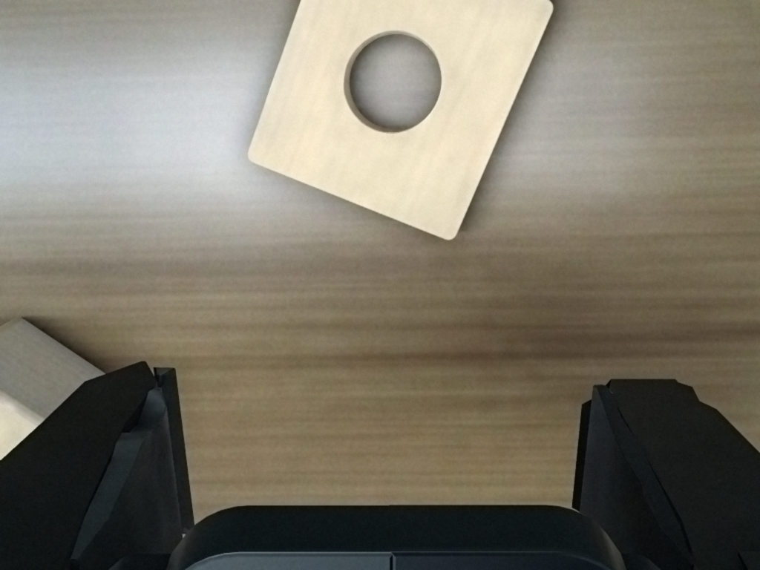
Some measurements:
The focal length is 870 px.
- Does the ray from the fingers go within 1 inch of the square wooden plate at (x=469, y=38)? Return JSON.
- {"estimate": false}
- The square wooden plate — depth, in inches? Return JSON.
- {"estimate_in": 6.2}
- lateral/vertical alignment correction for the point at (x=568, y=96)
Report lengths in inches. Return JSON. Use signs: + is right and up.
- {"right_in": 1.4, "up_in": 1.2}
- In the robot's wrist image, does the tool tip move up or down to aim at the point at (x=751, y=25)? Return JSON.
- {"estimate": "up"}
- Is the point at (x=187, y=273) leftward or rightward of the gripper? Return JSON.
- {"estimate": "left"}
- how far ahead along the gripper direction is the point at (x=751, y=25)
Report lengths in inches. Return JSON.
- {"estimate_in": 2.8}
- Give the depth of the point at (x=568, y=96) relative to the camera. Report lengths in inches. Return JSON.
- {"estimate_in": 6.6}
